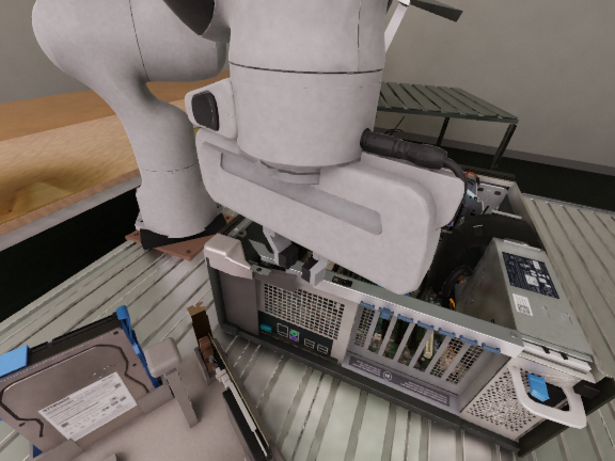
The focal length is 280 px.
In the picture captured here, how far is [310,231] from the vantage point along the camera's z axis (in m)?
0.200

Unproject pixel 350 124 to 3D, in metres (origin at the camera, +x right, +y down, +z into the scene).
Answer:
(0.023, -0.056, 0.147)

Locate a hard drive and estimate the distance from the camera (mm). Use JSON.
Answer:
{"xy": [58, 403], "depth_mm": 258}

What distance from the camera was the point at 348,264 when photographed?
0.192m

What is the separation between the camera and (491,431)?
33.9cm

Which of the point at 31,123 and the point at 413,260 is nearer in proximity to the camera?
the point at 413,260

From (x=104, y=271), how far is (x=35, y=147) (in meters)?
0.917

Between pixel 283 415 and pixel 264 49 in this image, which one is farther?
pixel 283 415

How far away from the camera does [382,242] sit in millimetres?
167

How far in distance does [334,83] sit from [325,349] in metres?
0.349

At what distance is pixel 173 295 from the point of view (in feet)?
1.608

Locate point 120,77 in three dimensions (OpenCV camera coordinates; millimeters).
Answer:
(-275, -225, 409)

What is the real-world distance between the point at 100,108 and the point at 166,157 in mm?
1460

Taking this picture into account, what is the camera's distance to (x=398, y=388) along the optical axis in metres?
0.368

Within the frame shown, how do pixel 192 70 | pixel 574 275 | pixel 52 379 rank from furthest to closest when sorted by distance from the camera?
pixel 574 275 > pixel 192 70 > pixel 52 379

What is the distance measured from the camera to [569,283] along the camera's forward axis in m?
0.582

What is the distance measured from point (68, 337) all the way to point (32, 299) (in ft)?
5.156

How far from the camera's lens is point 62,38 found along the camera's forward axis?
36.7 cm
